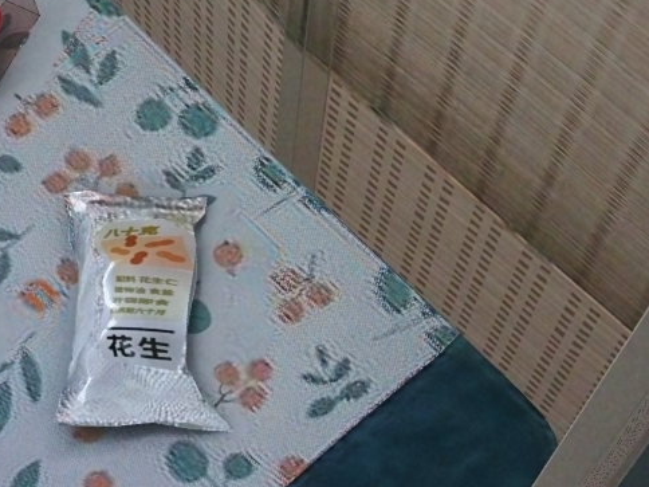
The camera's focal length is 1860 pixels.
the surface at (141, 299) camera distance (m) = 1.51
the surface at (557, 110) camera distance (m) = 1.66
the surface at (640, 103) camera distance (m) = 1.55
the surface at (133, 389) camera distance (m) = 1.49
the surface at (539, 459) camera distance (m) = 1.52
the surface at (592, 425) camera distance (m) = 0.66
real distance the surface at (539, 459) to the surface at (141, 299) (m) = 0.35
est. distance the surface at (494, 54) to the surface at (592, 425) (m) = 1.03
